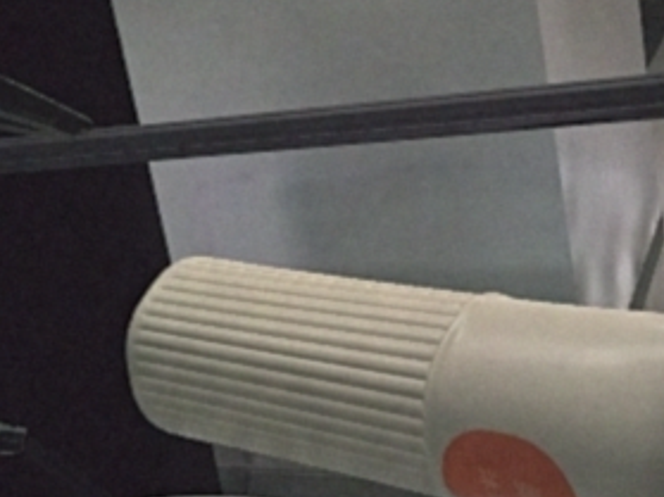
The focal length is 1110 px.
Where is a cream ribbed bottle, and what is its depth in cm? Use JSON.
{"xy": [643, 436], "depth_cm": 22.0}
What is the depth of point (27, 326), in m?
1.82
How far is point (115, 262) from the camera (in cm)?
173.8
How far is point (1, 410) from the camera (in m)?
1.58
